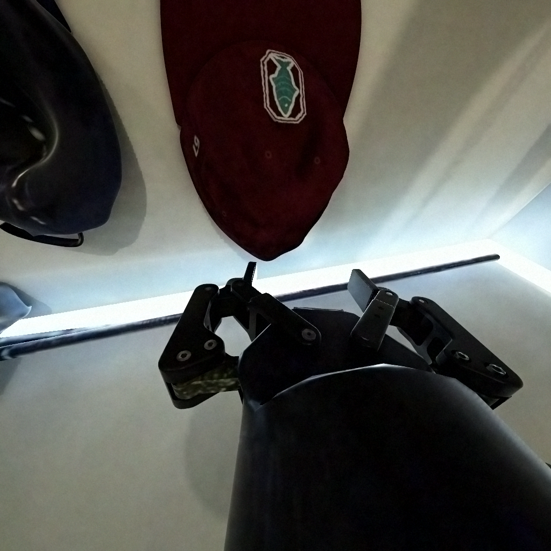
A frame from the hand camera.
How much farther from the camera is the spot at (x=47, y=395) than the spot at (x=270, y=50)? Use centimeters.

9.9 centimeters

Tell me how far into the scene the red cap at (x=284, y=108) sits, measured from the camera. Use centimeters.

15.1 centimeters

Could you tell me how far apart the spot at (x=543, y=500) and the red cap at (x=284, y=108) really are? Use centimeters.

21.9 centimeters

